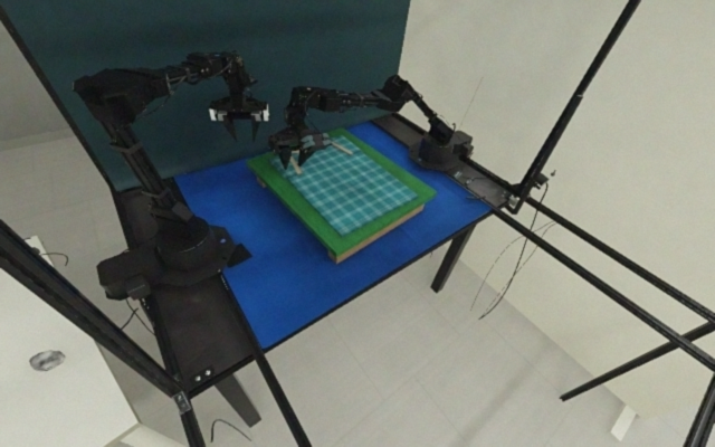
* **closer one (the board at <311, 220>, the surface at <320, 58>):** The board at <311, 220>.
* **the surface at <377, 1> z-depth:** 111 cm.
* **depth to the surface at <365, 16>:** 112 cm.
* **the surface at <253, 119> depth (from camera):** 84 cm.
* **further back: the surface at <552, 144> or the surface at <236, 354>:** The surface at <552, 144>.
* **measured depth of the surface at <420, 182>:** 100 cm.
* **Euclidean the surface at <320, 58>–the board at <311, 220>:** 66 cm.
